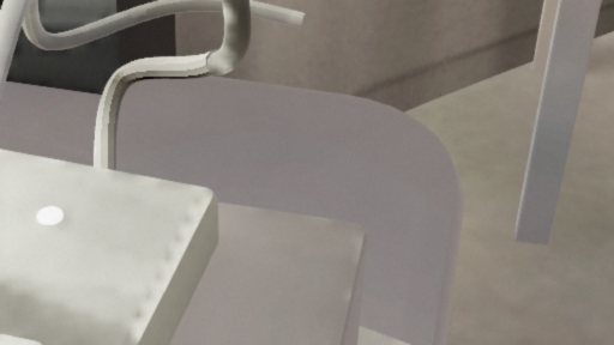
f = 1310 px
1. Measure the spot at (120,44) to the cord at (230,49), straight line. Report lengths in cm.
Going straight from the spot at (120,44) to the cord at (230,49) covers 49.8 centimetres.
2. Estimate, in the real 3D scene, the distance from the spot at (68,232) to the spot at (234,5). Report lengths in cm.
The distance of the spot at (68,232) from the spot at (234,5) is about 9.5 centimetres.
3. Would the spot at (120,44) be farther from the viewpoint than the spot at (120,256)? (yes/no)
Yes
4. Where along the depth axis is the spot at (77,58), counting from the camera in cm?
The spot at (77,58) sits 86.6 centimetres from the camera.
